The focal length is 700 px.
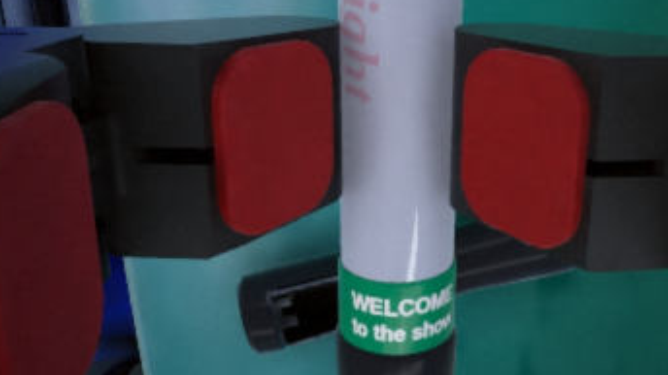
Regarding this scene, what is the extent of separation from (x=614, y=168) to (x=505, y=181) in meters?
0.02

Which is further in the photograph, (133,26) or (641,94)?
(133,26)

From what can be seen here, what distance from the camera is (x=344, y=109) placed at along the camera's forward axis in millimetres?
154

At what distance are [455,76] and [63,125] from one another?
7.9 cm

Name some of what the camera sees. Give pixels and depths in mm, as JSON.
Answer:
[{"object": "light wand", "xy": [270, 307], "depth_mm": 258}]

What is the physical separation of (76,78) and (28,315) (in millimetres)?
47

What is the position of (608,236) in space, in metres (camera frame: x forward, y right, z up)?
(0.116, 0.047, -0.008)

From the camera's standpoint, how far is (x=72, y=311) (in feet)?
0.29

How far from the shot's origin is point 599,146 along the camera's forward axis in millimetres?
110

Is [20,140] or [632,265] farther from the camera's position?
[632,265]

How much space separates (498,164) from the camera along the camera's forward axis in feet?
0.42

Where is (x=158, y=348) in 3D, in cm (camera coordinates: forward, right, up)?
(28.9, -6.6, -6.2)

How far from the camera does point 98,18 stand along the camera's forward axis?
24.5 centimetres

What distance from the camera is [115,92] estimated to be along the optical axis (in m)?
0.12

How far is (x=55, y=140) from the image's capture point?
0.08 m

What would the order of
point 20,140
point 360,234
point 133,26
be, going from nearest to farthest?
1. point 20,140
2. point 133,26
3. point 360,234

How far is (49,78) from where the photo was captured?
8.8 centimetres
